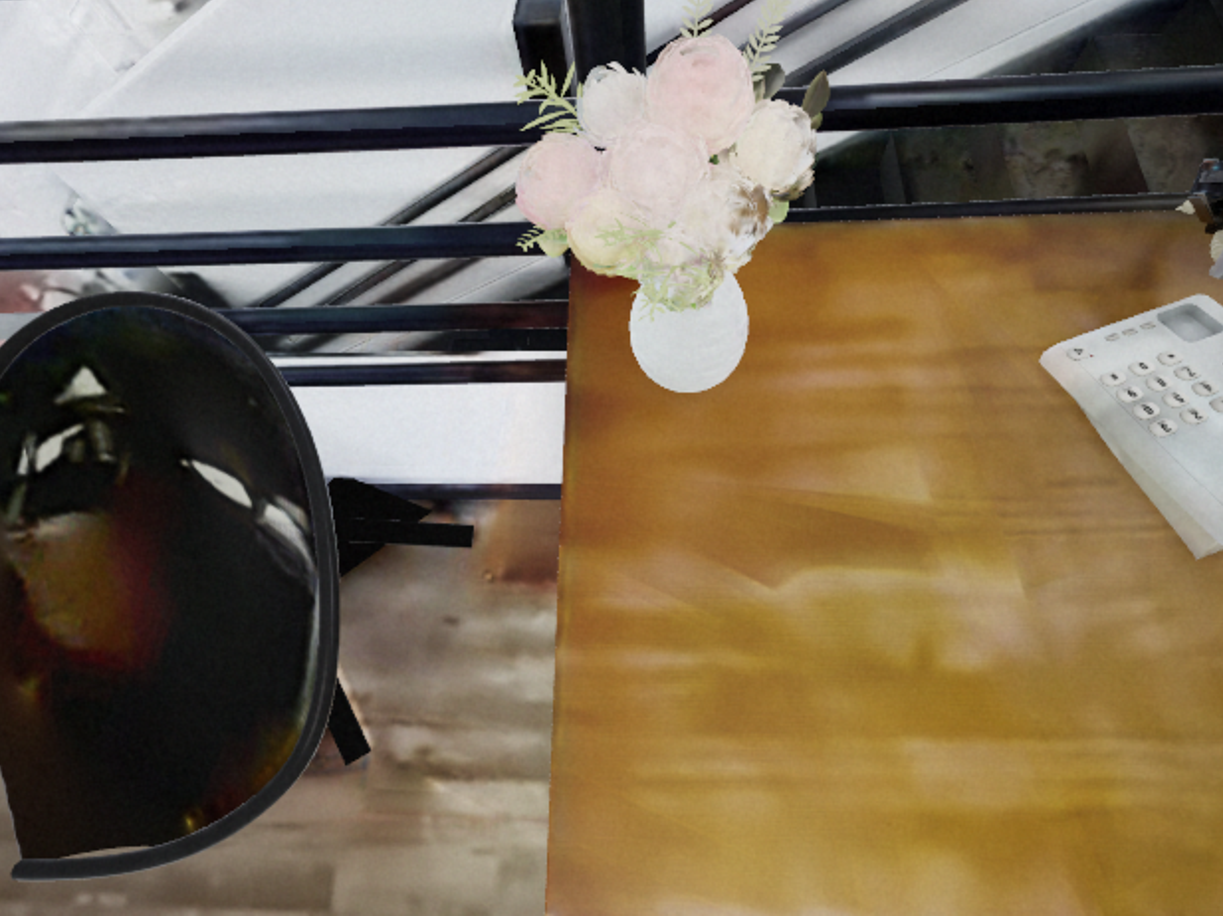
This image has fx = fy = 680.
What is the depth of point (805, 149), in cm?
37.6
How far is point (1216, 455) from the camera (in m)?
0.525
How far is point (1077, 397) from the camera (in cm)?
58.6
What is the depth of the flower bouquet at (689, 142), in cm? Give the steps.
Actual span ≈ 15.5 cm
Opposite edges: (533, 145), (816, 140)
Span in pixels = √((816 - 533)² + (145 - 140)²) = 283 px
Distance from the camera = focal length × actual span / span in pixels = 680 × 15.5 / 283 = 37.2 cm
